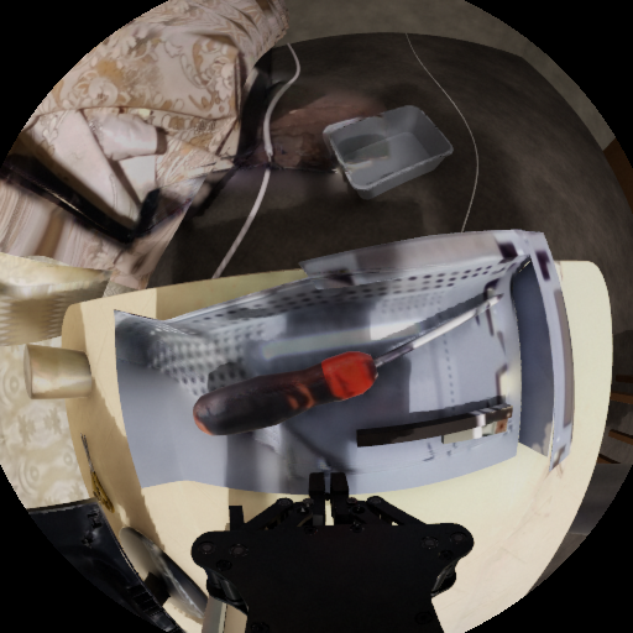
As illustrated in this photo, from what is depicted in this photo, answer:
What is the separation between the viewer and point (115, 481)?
0.595 feet

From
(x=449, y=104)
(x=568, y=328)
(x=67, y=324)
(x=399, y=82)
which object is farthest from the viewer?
(x=399, y=82)

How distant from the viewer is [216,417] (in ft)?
0.358

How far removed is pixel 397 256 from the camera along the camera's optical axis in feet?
0.333

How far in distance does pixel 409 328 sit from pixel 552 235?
110.3 cm

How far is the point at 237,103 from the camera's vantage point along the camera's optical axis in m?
0.432

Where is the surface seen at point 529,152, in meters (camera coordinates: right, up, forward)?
(1.058, 0.813, 0.649)

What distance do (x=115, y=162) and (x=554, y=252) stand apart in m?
1.410

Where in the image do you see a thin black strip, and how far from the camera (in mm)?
(440, 427), 111 mm

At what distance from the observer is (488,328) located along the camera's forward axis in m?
0.123

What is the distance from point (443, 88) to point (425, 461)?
1.638 metres

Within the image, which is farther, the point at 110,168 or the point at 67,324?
the point at 110,168

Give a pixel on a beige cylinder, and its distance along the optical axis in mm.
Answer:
(64,378), 158 mm

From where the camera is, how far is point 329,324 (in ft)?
0.447

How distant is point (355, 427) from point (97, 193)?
0.626 meters

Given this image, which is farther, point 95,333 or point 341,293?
point 95,333

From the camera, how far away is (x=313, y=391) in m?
0.110

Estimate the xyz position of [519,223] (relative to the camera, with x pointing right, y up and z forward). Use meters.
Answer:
(0.800, 0.367, 0.656)

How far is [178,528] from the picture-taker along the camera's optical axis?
6.18 inches
